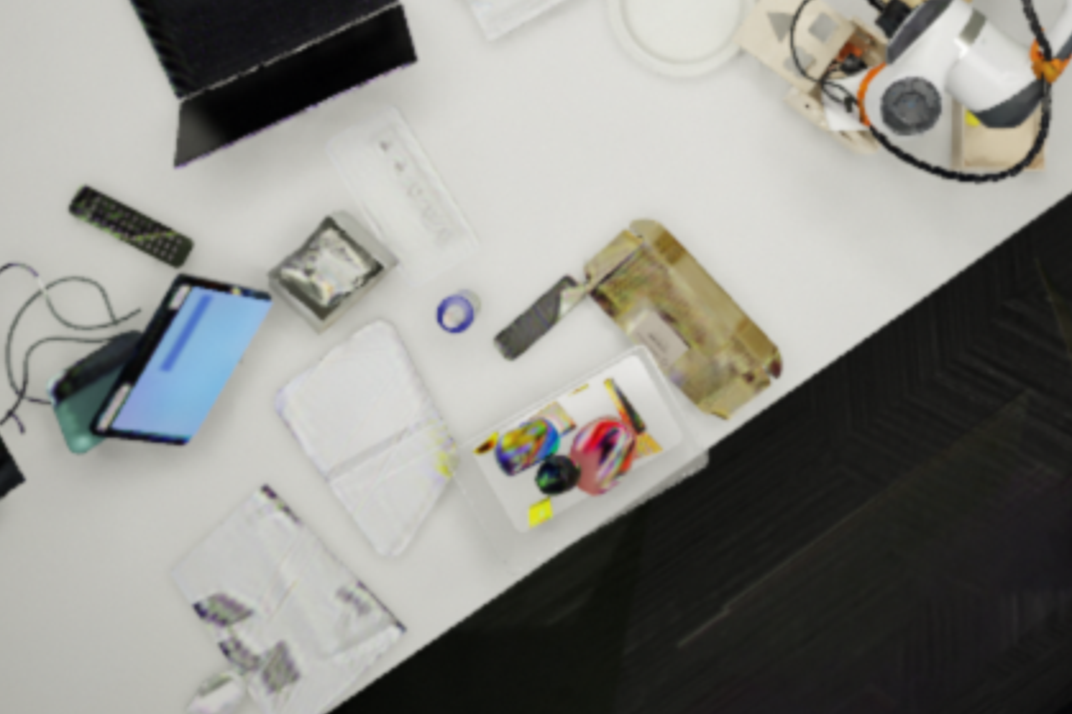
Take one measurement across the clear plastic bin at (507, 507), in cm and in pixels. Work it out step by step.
Physical size ~ 32.8 cm
Edges: (476, 516), (677, 401)
Apparent size = sqrt((677 - 476)**2 + (516 - 401)**2) = 232 px
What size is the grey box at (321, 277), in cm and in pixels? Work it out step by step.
Physical size ~ 15.0 cm
Edges: (291, 308), (368, 231)
Apparent size = sqrt((368 - 291)**2 + (308 - 231)**2) = 109 px
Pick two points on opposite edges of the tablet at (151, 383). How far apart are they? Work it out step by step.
Physical size ~ 34.1 cm
Edges: (70, 450), (264, 291)
Apparent size = sqrt((264 - 70)**2 + (450 - 291)**2) = 251 px
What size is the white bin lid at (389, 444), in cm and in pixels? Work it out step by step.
Physical size ~ 26.7 cm
Edges: (326, 356), (432, 504)
Apparent size = sqrt((432 - 326)**2 + (504 - 356)**2) = 182 px
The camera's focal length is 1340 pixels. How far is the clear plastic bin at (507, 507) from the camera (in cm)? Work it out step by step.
Depth = focal length * physical size / apparent size = 1340 * 32.8 / 232 = 189.4 cm
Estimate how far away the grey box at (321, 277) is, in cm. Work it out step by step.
Depth = focal length * physical size / apparent size = 1340 * 15.0 / 109 = 184.4 cm
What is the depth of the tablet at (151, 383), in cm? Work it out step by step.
Depth = focal length * physical size / apparent size = 1340 * 34.1 / 251 = 182.0 cm
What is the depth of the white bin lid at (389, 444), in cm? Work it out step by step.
Depth = focal length * physical size / apparent size = 1340 * 26.7 / 182 = 196.6 cm
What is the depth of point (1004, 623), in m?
2.830
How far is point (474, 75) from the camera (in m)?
1.980
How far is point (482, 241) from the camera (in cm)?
198.6
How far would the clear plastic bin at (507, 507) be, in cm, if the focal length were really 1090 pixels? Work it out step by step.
Depth = focal length * physical size / apparent size = 1090 * 32.8 / 232 = 154.1 cm
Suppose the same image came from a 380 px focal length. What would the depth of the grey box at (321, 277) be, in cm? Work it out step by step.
Depth = focal length * physical size / apparent size = 380 * 15.0 / 109 = 52.3 cm
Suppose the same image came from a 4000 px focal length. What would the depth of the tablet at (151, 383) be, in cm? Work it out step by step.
Depth = focal length * physical size / apparent size = 4000 * 34.1 / 251 = 543.4 cm
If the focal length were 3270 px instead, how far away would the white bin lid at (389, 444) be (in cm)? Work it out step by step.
Depth = focal length * physical size / apparent size = 3270 * 26.7 / 182 = 479.7 cm
